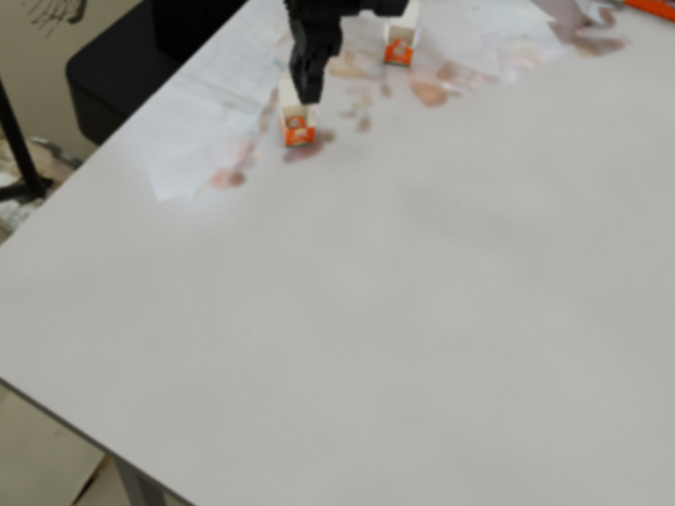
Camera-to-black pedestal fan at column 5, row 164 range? It's roughly 2.42 meters from the lens.
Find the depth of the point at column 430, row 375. The camera is 1.33 meters from the point at column 430, row 375.
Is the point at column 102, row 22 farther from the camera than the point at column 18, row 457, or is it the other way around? I think the point at column 102, row 22.
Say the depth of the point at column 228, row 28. I'd say 1.65 meters.
